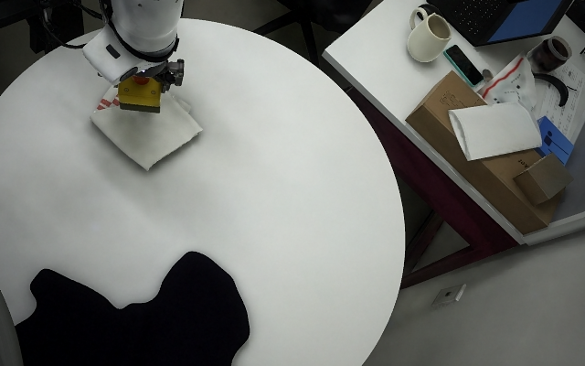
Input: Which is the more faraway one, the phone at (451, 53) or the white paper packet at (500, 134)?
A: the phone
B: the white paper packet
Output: A
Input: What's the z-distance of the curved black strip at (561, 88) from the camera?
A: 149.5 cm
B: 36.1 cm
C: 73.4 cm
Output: A
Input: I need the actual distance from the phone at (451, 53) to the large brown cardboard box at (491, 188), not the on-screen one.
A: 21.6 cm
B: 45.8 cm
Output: B
